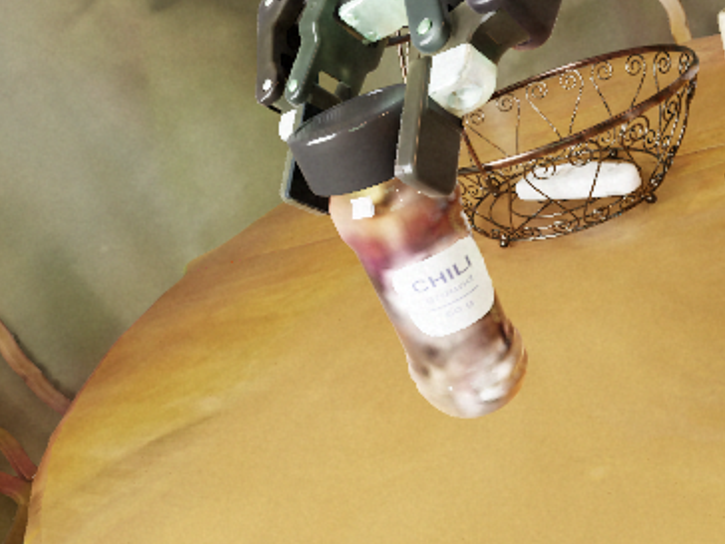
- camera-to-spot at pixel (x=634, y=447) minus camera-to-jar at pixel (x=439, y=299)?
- 13.5cm farther.
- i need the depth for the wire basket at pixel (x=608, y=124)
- I'd estimate 42.3cm.
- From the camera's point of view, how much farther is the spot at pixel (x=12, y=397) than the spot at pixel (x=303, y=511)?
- That's about 85.1cm.
